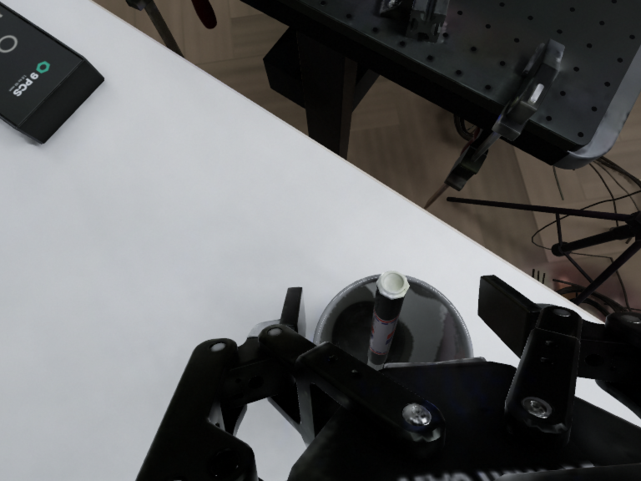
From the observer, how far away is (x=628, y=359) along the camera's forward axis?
0.336 ft

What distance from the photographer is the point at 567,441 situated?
0.065 m

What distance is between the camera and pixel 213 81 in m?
0.357

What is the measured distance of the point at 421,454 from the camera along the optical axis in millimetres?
64

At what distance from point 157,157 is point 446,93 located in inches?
11.73

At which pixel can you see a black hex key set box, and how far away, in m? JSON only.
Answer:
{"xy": [49, 94], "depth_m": 0.322}

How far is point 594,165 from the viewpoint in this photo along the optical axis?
1.079m

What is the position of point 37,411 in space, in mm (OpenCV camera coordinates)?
(-247, 149, 287)

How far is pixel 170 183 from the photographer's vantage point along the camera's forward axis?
331 mm

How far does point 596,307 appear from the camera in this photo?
0.977 m

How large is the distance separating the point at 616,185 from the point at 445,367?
4.504 ft

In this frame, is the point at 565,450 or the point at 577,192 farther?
the point at 577,192

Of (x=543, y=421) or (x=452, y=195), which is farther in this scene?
(x=452, y=195)

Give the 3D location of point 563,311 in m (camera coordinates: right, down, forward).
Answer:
(0.085, 0.025, 0.111)

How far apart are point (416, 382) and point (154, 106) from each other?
38.1cm

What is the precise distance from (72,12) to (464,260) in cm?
51.9

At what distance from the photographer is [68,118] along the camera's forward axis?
352 mm

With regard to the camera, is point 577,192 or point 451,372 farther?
point 577,192
